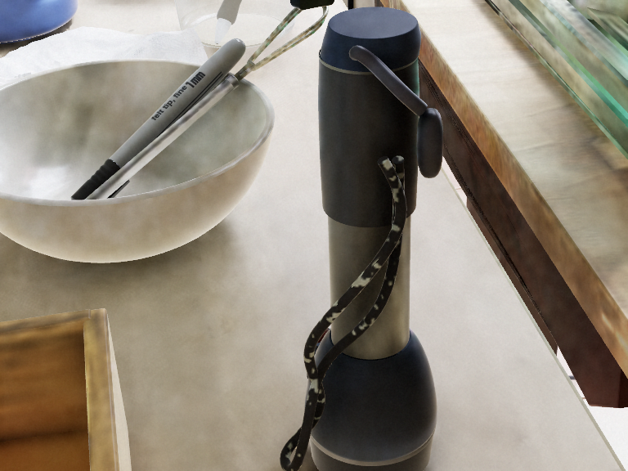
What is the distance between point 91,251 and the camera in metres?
0.442

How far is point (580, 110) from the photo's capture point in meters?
0.707

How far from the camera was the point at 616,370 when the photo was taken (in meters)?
0.560

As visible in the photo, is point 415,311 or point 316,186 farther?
point 316,186

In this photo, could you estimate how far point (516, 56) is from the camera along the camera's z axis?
2.582 ft

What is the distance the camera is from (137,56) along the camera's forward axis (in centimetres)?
65.1

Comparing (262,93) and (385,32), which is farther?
(262,93)

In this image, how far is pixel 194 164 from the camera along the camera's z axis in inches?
20.81

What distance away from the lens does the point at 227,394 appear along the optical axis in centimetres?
40.2

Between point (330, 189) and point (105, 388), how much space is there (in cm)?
8.8

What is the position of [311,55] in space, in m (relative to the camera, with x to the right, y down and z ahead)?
(-0.002, -0.110, 0.677)

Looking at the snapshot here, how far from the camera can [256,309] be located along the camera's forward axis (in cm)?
44.7

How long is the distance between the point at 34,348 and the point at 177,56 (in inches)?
13.16

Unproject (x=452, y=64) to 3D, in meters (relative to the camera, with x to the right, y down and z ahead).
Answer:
(0.097, -0.120, 0.778)

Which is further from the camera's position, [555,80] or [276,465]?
[555,80]

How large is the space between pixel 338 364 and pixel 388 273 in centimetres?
4.2

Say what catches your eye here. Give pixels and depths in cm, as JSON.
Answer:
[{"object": "dark flashlight", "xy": [364, 374], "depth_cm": 33.7}, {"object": "slim metallic utensil", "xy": [130, 171], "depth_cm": 48.6}]

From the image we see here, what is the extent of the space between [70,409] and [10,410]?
19mm
